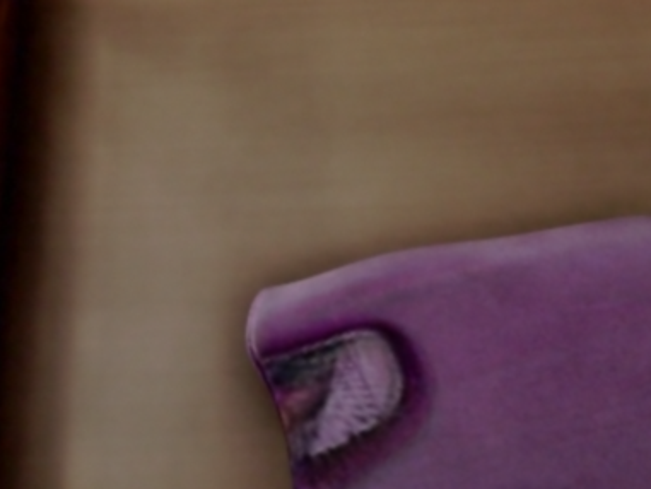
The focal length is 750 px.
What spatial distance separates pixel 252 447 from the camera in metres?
0.228

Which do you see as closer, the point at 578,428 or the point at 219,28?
the point at 578,428

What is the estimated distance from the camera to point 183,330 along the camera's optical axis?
0.238 meters

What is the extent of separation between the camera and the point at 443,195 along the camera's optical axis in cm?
25.9

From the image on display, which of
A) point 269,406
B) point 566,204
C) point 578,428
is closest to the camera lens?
point 578,428

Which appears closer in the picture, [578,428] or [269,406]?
[578,428]

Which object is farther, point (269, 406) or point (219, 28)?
point (219, 28)

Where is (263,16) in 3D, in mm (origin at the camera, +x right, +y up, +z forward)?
(-23, 85, 277)

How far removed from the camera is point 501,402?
0.681ft

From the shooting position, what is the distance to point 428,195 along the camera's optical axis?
25.9cm

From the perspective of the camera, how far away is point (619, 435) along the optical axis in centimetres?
20.6

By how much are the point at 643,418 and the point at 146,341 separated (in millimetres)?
144

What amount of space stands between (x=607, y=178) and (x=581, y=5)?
0.068m

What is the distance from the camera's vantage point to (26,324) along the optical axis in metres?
0.235

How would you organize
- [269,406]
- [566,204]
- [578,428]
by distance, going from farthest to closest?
[566,204], [269,406], [578,428]

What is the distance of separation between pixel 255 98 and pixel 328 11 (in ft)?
0.148

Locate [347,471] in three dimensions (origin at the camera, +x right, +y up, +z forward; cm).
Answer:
(0.5, -5.8, 19.3)

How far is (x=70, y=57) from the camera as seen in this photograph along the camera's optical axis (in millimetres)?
266

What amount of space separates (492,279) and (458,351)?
2.4 centimetres

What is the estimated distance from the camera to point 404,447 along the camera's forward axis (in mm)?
199

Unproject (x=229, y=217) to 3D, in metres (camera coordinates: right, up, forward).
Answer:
(-0.033, 0.009, 0.252)

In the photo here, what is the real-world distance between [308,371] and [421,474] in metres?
0.040

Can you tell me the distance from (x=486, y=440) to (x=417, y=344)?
0.100 ft
